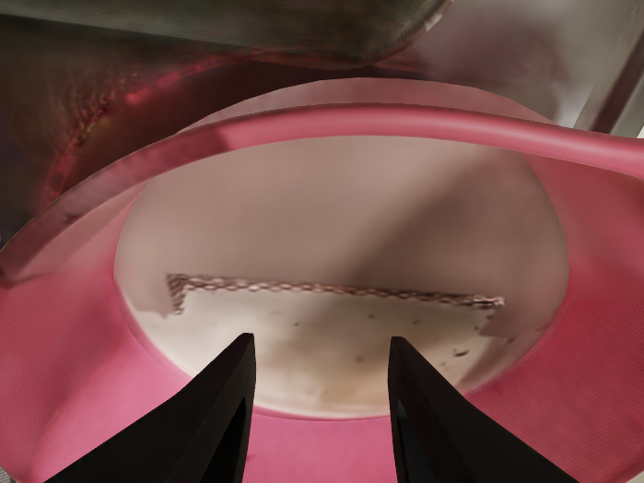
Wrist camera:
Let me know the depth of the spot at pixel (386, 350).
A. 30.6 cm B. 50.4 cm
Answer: A. 30.6 cm
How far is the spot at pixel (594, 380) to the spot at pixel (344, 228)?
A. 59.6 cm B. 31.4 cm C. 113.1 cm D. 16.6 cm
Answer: D. 16.6 cm
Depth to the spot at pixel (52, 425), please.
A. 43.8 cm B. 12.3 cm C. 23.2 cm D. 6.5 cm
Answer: C. 23.2 cm
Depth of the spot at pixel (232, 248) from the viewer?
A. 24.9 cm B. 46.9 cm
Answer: A. 24.9 cm
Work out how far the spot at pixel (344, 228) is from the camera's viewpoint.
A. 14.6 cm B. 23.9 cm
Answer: B. 23.9 cm
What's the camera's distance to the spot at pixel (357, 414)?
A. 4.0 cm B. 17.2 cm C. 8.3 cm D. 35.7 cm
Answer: D. 35.7 cm
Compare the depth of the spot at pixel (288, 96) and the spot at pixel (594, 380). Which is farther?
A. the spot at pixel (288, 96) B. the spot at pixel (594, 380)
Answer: B. the spot at pixel (594, 380)
